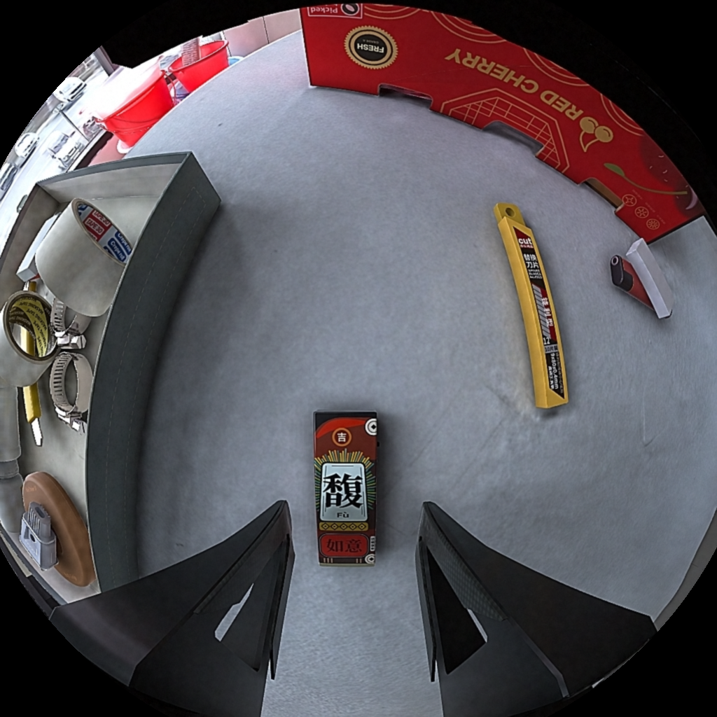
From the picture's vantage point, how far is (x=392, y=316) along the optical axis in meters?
0.117

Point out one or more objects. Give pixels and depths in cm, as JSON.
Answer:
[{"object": "steel hose clamp", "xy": [80, 363], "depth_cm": 9.7}, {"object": "cream tape roll", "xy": [74, 246], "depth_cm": 6.2}, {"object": "red patterned box", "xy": [351, 446], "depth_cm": 10.0}, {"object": "red lighter", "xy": [626, 274], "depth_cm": 11.1}, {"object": "yellow blade case", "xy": [537, 321], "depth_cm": 10.9}, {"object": "white block", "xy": [664, 299], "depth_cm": 9.9}]

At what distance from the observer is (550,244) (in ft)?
0.405

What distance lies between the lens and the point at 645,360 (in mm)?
118

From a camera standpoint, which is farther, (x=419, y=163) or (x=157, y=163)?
(x=419, y=163)

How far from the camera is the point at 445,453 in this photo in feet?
0.364

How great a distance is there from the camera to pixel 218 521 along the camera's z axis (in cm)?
10.5

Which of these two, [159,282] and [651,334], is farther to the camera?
[651,334]

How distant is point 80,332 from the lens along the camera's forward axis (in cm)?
10.4

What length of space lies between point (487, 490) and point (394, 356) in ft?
0.251

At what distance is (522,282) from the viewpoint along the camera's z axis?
0.113 m

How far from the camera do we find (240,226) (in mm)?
120

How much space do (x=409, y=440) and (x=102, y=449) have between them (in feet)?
0.438

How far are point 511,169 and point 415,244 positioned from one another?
9.7 centimetres

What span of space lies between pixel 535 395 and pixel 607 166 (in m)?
0.166

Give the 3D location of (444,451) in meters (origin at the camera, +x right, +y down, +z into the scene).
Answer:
(0.037, 0.040, 0.111)

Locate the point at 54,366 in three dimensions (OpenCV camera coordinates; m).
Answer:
(-0.176, 0.005, 0.092)
